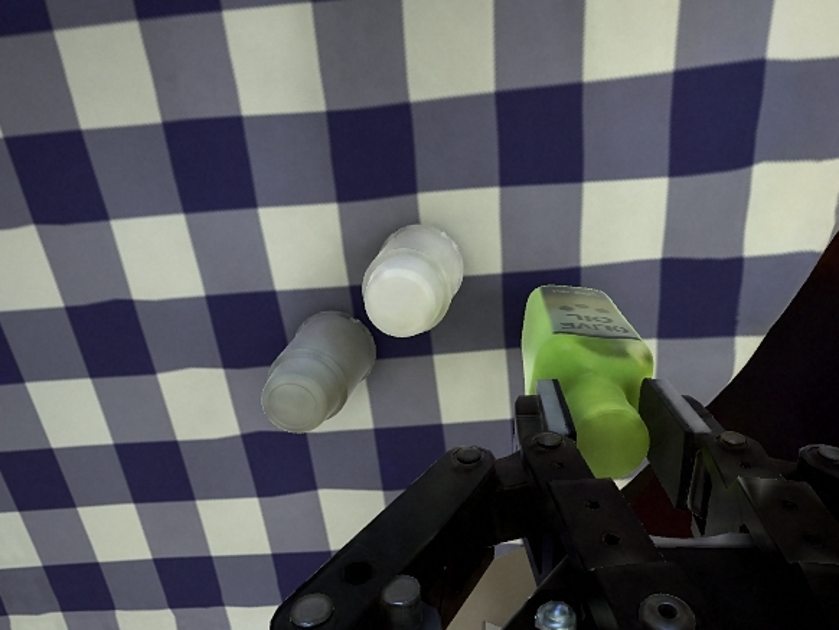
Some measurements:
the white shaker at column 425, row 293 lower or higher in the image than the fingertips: higher
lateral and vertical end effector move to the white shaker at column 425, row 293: left: 5.9 cm, up: 2.1 cm
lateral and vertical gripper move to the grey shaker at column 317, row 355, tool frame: left: 11.1 cm, down: 1.3 cm
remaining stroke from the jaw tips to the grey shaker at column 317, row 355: 8.2 cm
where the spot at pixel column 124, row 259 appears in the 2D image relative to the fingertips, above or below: above
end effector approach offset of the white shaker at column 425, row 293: 6.0 cm
